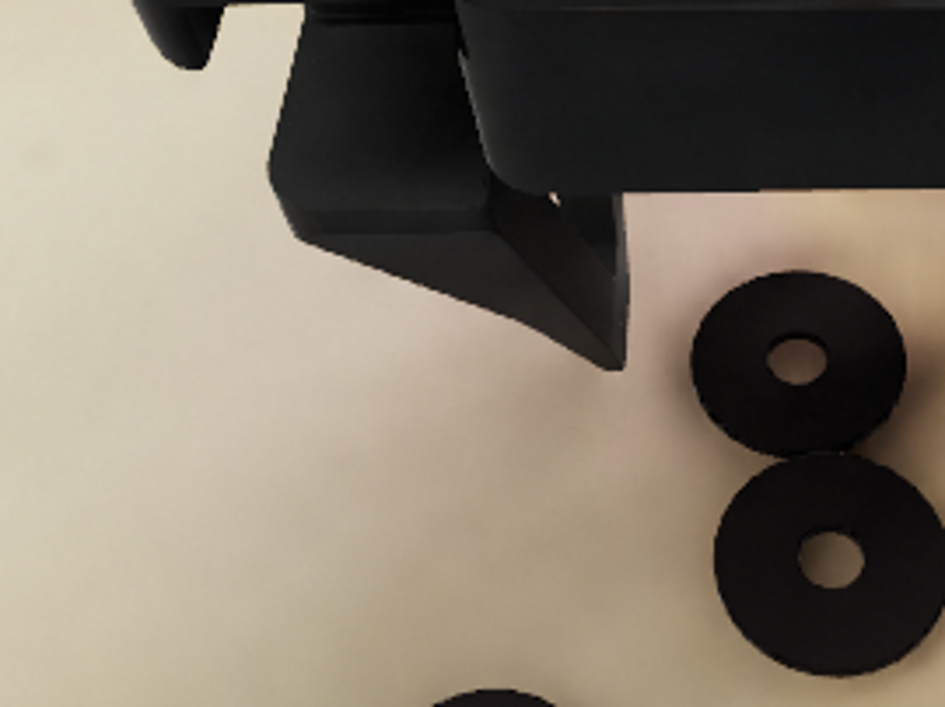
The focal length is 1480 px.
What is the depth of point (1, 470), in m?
0.21
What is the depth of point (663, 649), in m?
0.18
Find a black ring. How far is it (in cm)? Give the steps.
Location: (806, 428)
Endpoints: (690, 364), (906, 364)
Apparent size = 906 - 690 = 216 px
True size: about 2.9 cm
Depth = focal length * true size / apparent size = 1480 * 2.9 / 216 = 19.9 cm
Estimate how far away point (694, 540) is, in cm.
19.1
